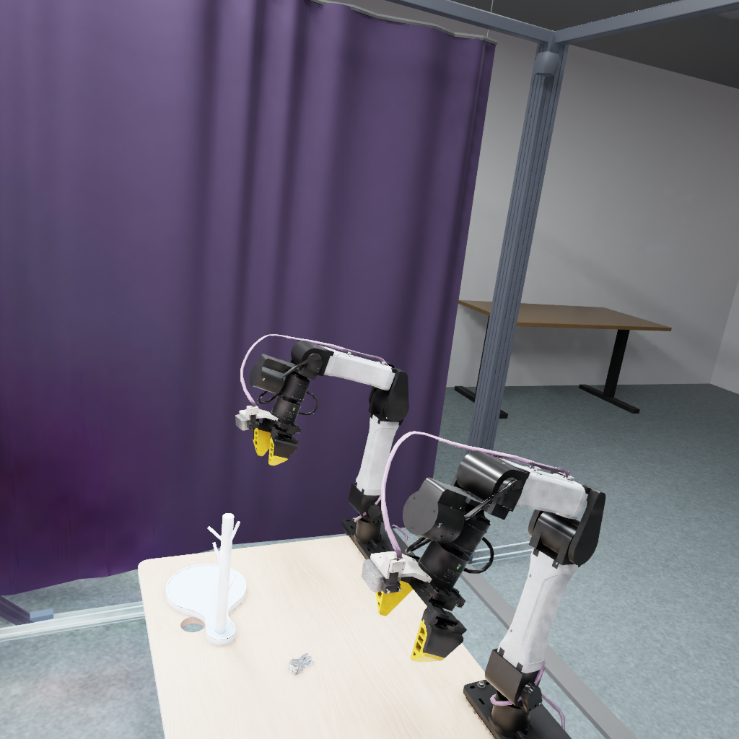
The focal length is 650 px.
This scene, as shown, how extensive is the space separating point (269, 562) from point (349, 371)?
500 mm

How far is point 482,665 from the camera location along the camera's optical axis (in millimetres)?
2184

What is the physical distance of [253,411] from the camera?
1.37 meters

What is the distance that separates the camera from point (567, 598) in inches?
103.32

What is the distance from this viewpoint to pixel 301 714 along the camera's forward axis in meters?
1.12

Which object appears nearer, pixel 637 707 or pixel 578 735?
pixel 578 735

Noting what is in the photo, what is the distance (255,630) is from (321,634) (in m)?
0.13

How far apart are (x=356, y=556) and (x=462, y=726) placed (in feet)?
1.77

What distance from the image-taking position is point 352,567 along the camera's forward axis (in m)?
1.57

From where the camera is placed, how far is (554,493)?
959 millimetres

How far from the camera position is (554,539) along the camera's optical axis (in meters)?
1.03

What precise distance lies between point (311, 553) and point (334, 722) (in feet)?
1.70

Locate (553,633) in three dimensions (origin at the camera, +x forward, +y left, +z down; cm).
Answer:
(239.8, -67.9, 97.5)

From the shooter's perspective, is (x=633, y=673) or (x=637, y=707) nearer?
(x=637, y=707)

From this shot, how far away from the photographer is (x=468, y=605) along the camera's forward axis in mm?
2500

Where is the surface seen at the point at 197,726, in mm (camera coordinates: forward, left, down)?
(1069, 284, 588)

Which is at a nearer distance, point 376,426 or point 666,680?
point 376,426
